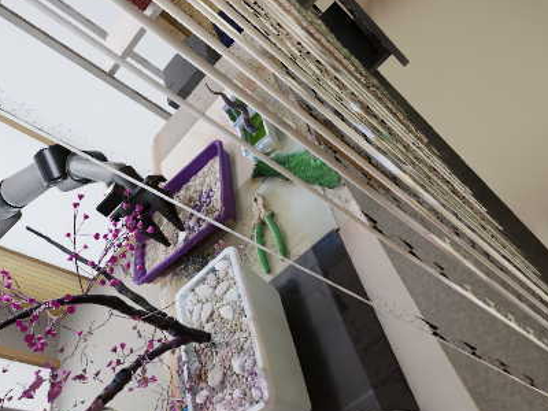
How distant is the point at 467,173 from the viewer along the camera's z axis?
5.305 feet

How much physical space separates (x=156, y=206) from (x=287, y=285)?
0.250m

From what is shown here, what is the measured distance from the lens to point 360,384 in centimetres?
60.9

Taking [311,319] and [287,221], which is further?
[287,221]

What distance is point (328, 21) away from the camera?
2.141 m

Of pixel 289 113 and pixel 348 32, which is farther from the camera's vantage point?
pixel 348 32

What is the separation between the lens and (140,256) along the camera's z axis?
3.684ft

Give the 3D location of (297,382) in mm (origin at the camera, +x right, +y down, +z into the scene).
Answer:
(32, 242, 645)

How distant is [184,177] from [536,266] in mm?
991

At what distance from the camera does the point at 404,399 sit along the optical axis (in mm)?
561

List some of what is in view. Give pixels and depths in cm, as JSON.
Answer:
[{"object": "black slab", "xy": [355, 363], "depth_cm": 62.8}, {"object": "white planter", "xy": [258, 344], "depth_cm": 59.2}, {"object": "artificial purple flower tree", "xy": [182, 339], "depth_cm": 63.1}]

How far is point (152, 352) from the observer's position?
1.986 ft

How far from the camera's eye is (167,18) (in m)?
2.337

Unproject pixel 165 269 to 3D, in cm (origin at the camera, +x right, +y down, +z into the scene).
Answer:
(-24.1, 14.1, 104.1)

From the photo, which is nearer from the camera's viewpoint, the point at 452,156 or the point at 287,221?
the point at 287,221

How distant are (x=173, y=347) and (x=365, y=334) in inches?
10.00

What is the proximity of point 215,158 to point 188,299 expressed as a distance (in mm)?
441

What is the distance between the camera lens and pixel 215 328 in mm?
676
